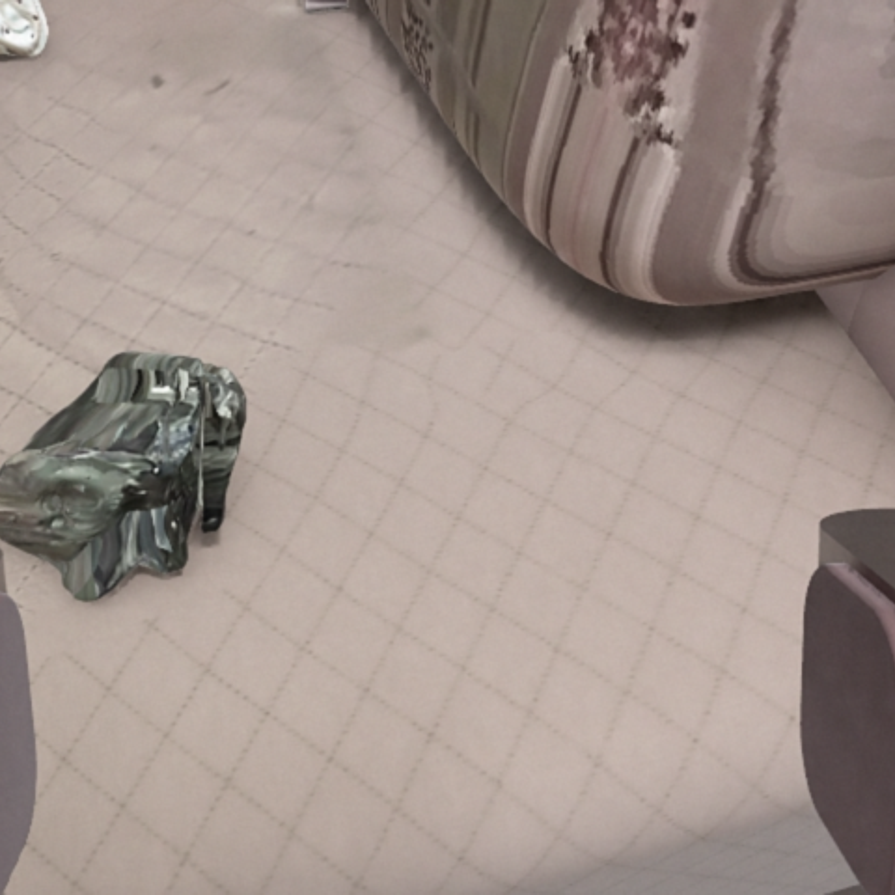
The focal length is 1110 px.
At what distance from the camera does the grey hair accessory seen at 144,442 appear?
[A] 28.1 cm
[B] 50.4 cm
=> B
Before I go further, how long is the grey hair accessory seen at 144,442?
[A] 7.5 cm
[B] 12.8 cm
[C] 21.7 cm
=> B
